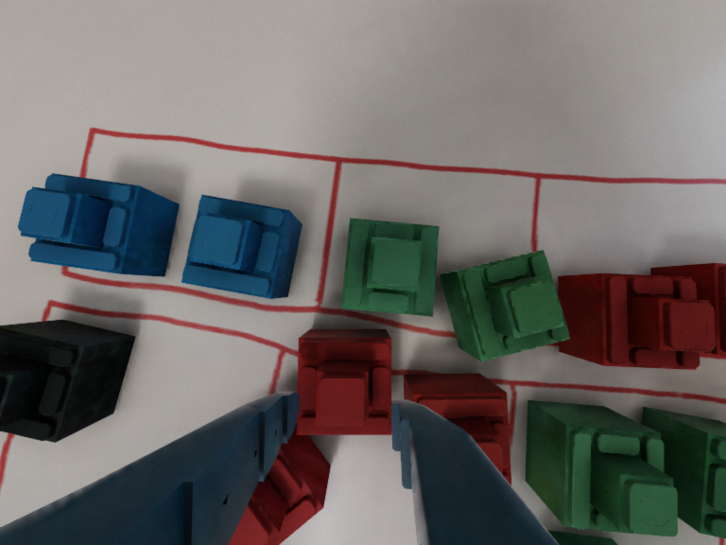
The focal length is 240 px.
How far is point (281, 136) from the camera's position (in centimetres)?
10.9

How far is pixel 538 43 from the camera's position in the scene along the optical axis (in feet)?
0.371

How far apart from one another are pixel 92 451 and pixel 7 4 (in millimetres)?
204

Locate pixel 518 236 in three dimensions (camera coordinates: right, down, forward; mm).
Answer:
(68, -16, 107)

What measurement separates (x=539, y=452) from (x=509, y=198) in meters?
0.102

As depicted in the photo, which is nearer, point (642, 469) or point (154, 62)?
point (642, 469)

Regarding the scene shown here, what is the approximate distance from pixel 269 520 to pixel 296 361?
4.7 centimetres

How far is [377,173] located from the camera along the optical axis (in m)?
0.108

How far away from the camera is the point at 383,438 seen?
100 mm

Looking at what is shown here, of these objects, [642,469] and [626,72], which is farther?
[626,72]

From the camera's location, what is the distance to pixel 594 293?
0.290ft

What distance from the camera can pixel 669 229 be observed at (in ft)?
0.352

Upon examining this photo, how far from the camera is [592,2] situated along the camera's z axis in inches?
4.51

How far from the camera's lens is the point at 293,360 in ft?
0.336

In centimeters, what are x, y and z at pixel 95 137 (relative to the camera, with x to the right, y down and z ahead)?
(-11.9, -6.0, 10.9)

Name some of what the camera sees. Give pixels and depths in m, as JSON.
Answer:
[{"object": "black block", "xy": [61, 372], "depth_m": 0.081}, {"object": "green block", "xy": [615, 473], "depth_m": 0.073}, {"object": "blue block", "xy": [260, 238], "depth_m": 0.086}, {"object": "red block", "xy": [348, 363], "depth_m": 0.081}]

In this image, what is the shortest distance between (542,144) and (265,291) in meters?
0.133
